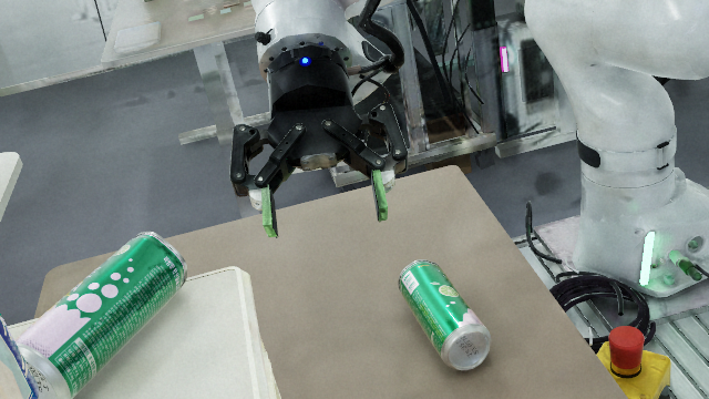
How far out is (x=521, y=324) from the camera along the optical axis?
0.814 metres

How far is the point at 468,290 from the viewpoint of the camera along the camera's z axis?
87.8 centimetres

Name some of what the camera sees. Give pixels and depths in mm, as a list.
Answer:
- green drink can (453, 320): 756 mm

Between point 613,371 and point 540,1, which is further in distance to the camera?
point 540,1

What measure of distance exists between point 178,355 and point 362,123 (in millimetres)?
265

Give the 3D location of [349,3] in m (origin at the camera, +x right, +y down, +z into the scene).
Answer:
(-0.005, -0.187, 0.748)

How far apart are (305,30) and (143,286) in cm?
27.9

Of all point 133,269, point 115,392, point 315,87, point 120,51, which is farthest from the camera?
point 120,51

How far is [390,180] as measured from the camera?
2.152ft

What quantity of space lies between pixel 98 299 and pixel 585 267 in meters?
0.691

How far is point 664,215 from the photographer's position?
0.951 meters

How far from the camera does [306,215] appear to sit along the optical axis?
108.7 cm

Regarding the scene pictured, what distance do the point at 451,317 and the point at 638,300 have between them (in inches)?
12.35

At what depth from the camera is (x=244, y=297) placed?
0.575 metres

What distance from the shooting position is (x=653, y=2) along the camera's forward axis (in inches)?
31.20

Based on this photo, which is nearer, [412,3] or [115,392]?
[115,392]

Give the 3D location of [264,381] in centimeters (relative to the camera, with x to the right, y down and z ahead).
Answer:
(-5.8, 11.7, 50.2)

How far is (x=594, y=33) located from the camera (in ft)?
2.809
